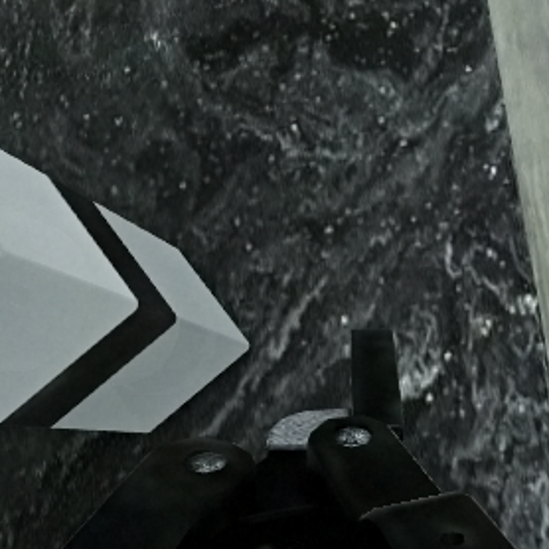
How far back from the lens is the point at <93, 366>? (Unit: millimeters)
242 millimetres
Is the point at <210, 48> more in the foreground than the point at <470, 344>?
No
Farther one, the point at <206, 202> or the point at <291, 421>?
The point at <206, 202>
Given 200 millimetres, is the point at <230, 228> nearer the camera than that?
No
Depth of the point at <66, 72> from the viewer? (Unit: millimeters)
356 millimetres
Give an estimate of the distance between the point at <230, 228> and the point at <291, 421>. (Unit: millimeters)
193 millimetres
